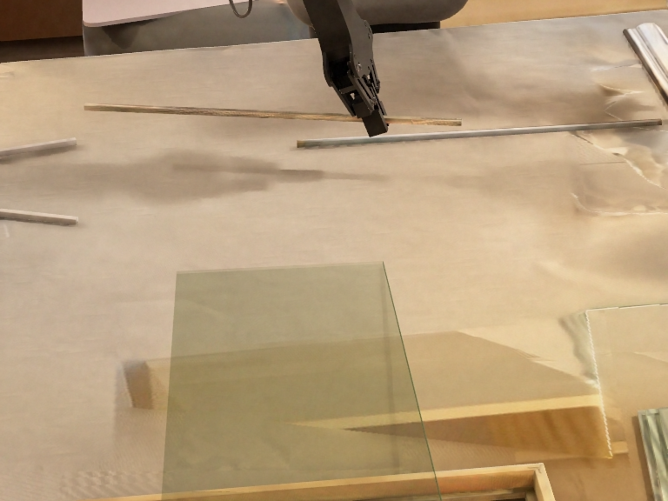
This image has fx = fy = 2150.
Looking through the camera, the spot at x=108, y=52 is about 2.6 metres away.
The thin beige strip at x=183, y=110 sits 1.7 metres from the camera.
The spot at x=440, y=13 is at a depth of 2.0 metres.
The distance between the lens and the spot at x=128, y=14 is 2.6 metres.
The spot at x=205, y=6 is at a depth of 2.6 metres.
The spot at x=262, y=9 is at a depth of 2.6 metres.
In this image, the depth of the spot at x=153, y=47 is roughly 2.6 metres.
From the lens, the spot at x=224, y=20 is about 2.6 metres away.
